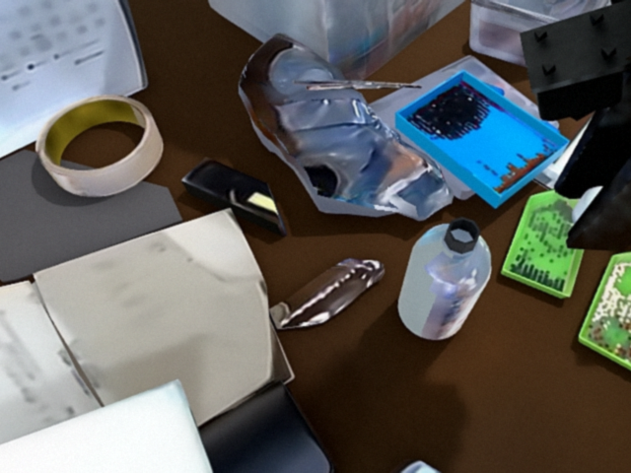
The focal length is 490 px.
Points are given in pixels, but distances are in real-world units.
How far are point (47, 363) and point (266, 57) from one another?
27.9cm

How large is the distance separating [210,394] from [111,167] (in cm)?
19.3

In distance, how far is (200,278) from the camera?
1.129 ft

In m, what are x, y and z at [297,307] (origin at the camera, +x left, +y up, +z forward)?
(0.012, -0.048, 0.332)

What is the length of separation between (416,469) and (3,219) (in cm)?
35.2

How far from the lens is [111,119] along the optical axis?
1.448ft

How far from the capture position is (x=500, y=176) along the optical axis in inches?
14.45

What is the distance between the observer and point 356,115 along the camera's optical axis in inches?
14.37

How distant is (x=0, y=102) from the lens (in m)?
0.40

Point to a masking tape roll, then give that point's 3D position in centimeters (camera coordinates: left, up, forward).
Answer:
(107, 103), at (17.8, 11.4, 42.6)

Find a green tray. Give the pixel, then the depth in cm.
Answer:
[630,327], 32.4 cm

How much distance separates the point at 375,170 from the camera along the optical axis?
352 mm

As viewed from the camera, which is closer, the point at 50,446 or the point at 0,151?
the point at 50,446

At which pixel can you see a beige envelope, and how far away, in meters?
[171, 321], 0.328 meters

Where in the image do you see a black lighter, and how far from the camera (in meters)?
(219, 188), 0.378 meters

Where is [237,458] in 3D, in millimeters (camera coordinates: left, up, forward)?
(43, -123, 273)

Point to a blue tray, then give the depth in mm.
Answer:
(471, 124), 396 mm

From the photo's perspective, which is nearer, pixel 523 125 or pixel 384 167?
pixel 384 167

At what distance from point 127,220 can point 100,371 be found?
0.402ft

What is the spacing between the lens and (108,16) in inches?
15.83

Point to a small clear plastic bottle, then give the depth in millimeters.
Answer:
(448, 257), 259 millimeters

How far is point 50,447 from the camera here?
0.790 ft

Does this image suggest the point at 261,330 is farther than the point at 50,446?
Yes
